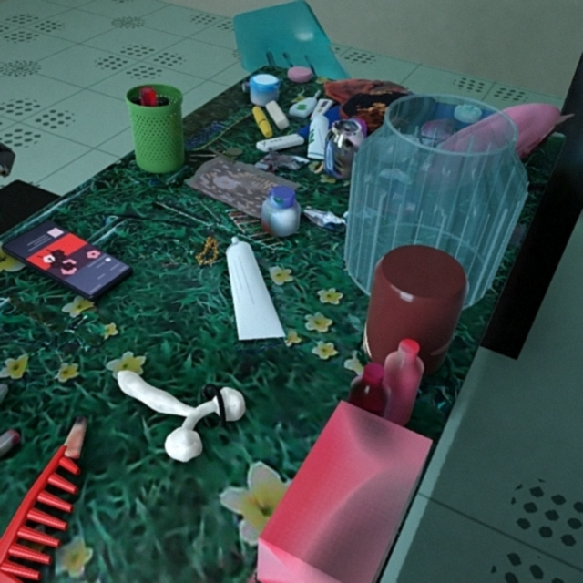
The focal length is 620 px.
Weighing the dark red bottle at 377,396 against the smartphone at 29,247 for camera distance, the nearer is the dark red bottle.
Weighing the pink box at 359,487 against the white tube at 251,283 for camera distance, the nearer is the pink box.
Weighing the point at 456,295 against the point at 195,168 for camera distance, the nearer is the point at 456,295.
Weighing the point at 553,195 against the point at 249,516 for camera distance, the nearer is the point at 249,516.
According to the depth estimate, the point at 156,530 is 0.528m from the camera.
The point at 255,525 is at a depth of 0.536m.
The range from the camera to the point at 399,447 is 0.519m.
